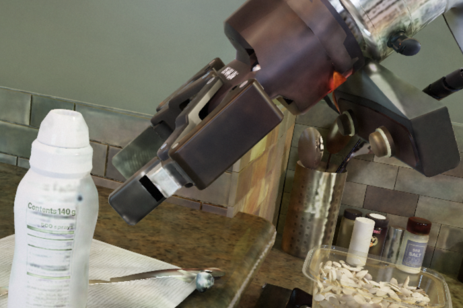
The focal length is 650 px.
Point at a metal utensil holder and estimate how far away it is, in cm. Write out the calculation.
Location: (308, 219)
Edge pixels: (303, 259), (323, 161)
Apparent size = sqrt((323 - 303)**2 + (259 - 161)**2) = 100 px
Physical size ~ 20.3 cm
Depth = focal length * physical size / apparent size = 650 * 20.3 / 100 = 131.9 cm
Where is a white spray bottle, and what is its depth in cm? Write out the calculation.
Location: (48, 210)
Edge pixels: (10, 271), (88, 277)
Apparent size = sqrt((88 - 10)**2 + (277 - 271)**2) = 78 px
Physical size ~ 5.0 cm
Depth = focal length * physical size / apparent size = 650 * 5.0 / 78 = 41.7 cm
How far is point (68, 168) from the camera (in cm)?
38.9
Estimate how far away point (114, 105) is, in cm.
92.7
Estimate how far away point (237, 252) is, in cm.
77.0
